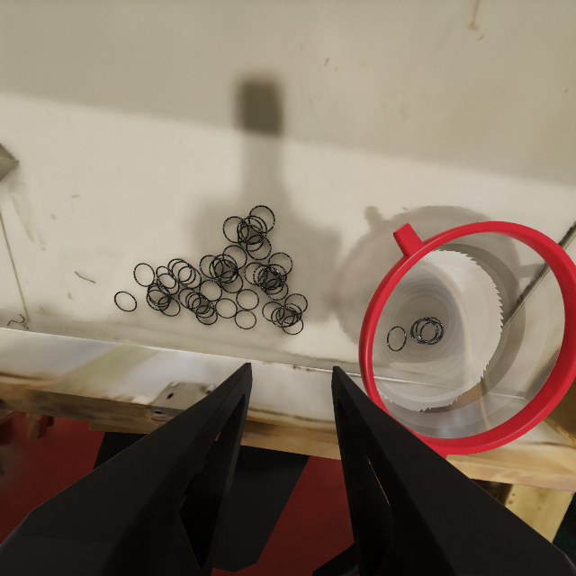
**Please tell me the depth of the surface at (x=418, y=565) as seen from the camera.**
~3.5 centimeters

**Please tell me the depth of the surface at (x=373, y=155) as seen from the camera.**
~12.3 centimeters

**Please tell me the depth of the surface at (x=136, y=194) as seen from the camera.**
~13.6 centimeters

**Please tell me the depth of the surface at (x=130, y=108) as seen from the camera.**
~12.0 centimeters

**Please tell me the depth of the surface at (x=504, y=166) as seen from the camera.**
~12.2 centimeters

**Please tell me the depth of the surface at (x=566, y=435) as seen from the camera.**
~15.5 centimeters

